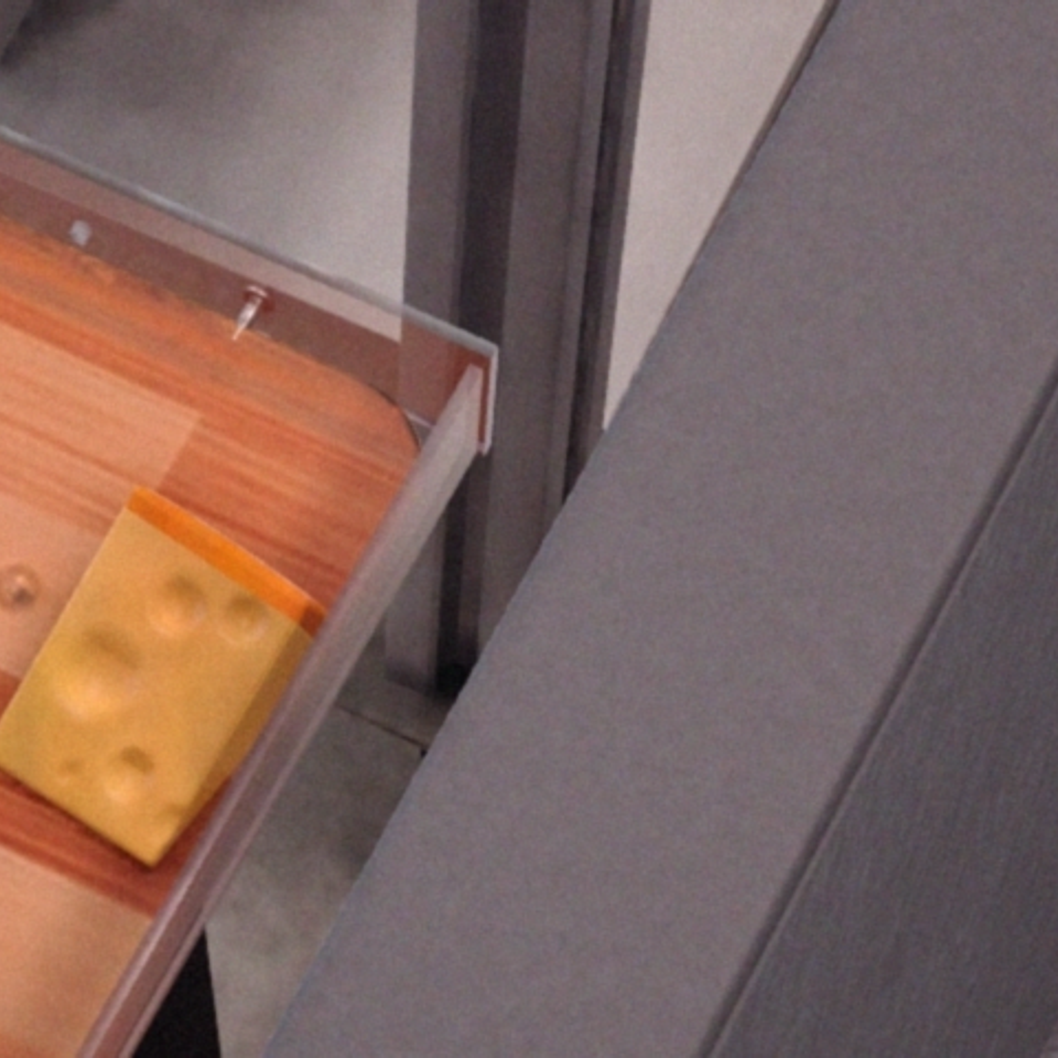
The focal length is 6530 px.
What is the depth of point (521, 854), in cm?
92.6
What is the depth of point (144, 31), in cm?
165.3
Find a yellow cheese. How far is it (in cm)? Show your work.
Location: (139, 732)
Opposite edges: (77, 817), (235, 543)
Apparent span = √((235 − 77)² + (817 − 543)²) = 316 px
Actual span ≈ 5.7 cm
Depth = focal length × actual span / apparent span = 6530 × 5.7 / 316 = 117.8 cm
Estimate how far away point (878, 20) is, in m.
0.984
